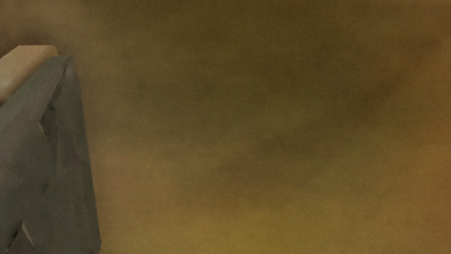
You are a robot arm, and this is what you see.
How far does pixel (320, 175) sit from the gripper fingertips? About 2.3 cm.
